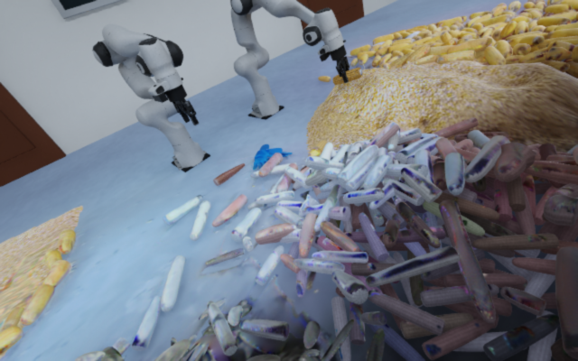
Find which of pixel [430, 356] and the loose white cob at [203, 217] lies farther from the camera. loose white cob at [203, 217]
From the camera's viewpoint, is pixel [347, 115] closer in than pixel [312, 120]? Yes
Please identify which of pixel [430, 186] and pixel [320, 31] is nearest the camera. pixel [430, 186]
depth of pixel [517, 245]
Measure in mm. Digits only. 571
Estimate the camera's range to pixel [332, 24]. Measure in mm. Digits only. 1254
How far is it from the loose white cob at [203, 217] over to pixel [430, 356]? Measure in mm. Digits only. 858
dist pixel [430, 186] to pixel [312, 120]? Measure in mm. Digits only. 1008
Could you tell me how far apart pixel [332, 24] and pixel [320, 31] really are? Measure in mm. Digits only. 64
